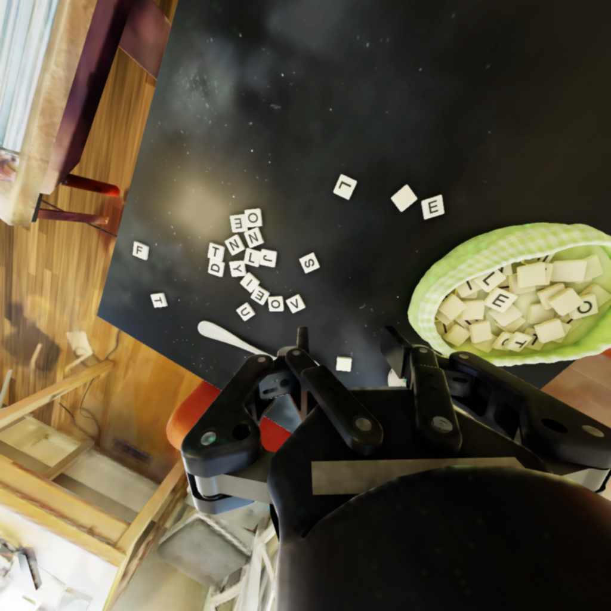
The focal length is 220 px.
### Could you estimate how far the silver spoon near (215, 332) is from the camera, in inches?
Somewhere near 11.9 in.

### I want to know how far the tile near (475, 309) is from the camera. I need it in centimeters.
Roughly 21.0 cm from the viewpoint.

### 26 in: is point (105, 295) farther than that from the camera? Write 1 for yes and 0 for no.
0

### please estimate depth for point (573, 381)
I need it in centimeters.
Its depth is about 45.1 cm.

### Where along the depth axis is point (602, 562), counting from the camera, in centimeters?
Roughly 2.6 cm from the viewpoint.

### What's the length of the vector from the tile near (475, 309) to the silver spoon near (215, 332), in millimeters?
I'd say 304 mm.

